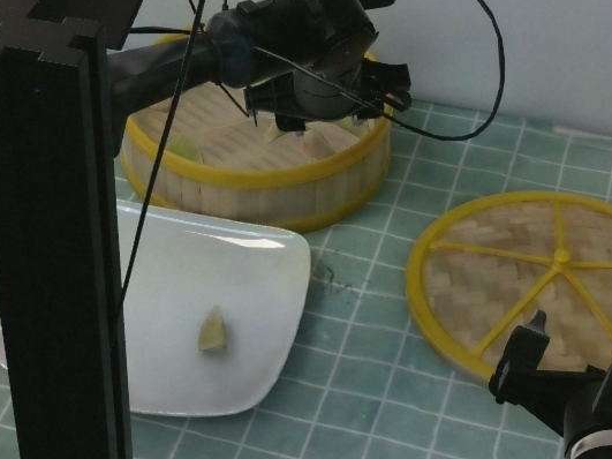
Which of the black cable at column 178, row 93 or the dumpling at column 324, row 150 is the shorter distance from the camera?
A: the dumpling
B: the black cable
Answer:
B
Which of the spot at pixel column 16, row 19 and the spot at pixel column 311, row 84 is at the front, depth-wise?
A: the spot at pixel column 311, row 84
B: the spot at pixel column 16, row 19
Answer:
B
So how far away from us is the spot at pixel column 214, row 384 in this picture?
A: 0.636 meters
B: 3.802 meters
C: 1.154 meters
D: 2.094 meters
Answer:
C
Do you think the spot at pixel column 446, row 265 or the spot at pixel column 424, row 92 is closer to the camera?
A: the spot at pixel column 424, row 92
B: the spot at pixel column 446, row 265
Answer:
B
Identify whichever of the spot at pixel column 497, row 433 and the spot at pixel column 385, row 60 lies farther from the camera.
A: the spot at pixel column 385, row 60
B: the spot at pixel column 497, row 433
Answer:
A
I'm wondering how far the dumpling at column 324, row 150 is from the black cable at column 178, row 93.
A: 0.752 meters
B: 1.525 meters
Answer:
A
